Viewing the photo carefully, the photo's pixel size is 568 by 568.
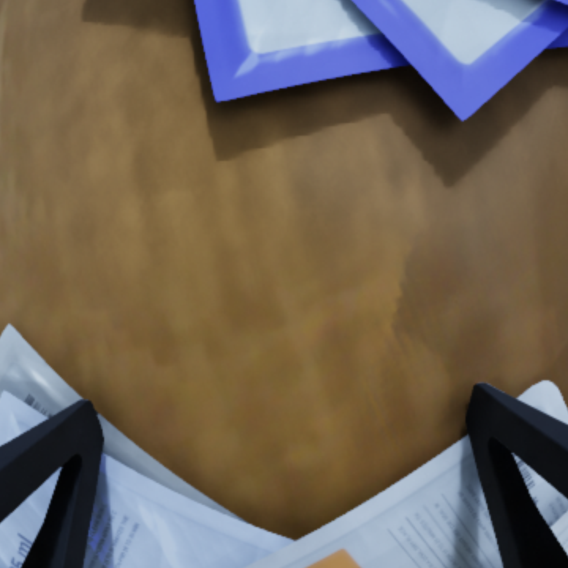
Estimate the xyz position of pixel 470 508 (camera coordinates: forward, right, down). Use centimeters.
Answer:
(11.1, 5.4, 6.8)

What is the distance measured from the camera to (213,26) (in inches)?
3.46

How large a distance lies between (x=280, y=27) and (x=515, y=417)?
10.1 centimetres

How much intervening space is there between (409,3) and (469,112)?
0.097 feet

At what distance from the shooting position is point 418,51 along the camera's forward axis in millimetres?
87

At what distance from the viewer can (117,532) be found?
0.111m

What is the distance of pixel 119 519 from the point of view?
4.35 inches

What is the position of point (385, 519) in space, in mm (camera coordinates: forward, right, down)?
(111, 28, 68)

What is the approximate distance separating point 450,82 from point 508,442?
8.2 cm

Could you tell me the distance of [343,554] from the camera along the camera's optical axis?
0.365ft

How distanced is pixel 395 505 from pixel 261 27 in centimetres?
12.8

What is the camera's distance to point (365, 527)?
0.366ft

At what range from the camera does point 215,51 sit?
8.9cm

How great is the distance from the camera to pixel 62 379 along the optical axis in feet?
0.360

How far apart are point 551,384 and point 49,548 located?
0.137m

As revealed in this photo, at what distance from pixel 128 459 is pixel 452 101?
0.124 metres

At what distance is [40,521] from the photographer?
110 millimetres

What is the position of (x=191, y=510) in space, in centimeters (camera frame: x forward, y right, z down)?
(11.2, -2.6, 6.4)
